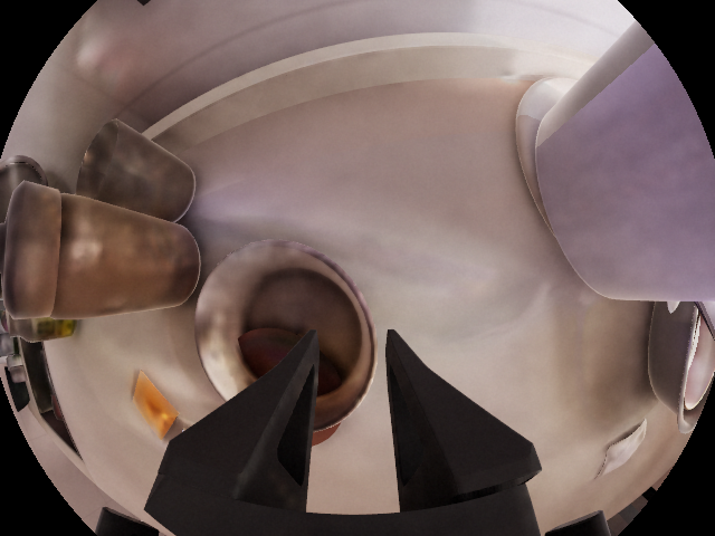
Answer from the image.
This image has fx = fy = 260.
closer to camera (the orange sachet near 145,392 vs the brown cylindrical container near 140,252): the brown cylindrical container
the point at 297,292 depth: 17 cm
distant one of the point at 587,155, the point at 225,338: the point at 225,338
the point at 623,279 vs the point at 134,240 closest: the point at 623,279
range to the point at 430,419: 5 cm
